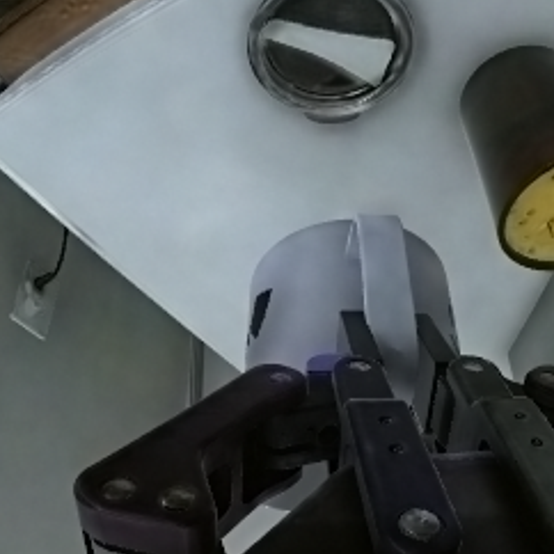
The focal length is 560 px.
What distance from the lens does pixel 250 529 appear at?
3.128 ft

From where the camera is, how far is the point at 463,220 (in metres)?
0.41

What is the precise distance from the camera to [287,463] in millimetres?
119

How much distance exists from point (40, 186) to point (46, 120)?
6.3 centimetres

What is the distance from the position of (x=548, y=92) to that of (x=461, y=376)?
20.0cm

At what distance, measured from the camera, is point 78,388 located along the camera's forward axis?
91.6 cm

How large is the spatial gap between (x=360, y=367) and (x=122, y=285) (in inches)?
41.39

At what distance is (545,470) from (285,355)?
4.75 inches

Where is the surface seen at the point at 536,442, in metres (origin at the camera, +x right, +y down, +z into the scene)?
(0.045, 0.029, 0.087)

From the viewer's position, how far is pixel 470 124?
0.976ft

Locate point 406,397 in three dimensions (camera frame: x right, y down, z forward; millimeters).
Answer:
(37, 34, 152)

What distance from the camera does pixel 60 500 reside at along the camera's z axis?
0.79m

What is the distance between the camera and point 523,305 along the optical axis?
0.50m

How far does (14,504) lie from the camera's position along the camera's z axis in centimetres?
70.9

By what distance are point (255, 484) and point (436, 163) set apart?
295mm

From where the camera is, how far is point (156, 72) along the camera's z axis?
0.998 ft

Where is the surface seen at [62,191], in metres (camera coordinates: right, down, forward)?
(-0.154, -0.063, 0.379)
